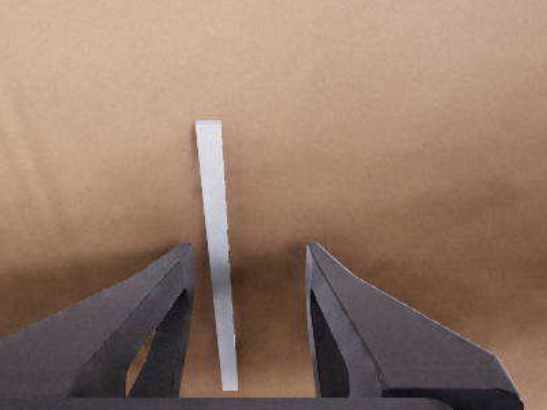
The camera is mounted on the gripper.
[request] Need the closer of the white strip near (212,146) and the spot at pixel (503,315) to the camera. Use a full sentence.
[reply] The white strip near (212,146) and the spot at pixel (503,315) differ in depth, and the closer of them is the white strip near (212,146).
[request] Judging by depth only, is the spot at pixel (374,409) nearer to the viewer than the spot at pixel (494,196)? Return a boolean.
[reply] true
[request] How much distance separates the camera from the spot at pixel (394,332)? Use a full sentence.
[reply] The spot at pixel (394,332) lies at roughly 74 mm from the camera.
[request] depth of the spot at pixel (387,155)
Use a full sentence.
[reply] From the viewpoint of this photo, the spot at pixel (387,155) is 121 mm away.
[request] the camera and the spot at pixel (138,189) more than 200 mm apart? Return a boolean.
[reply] false
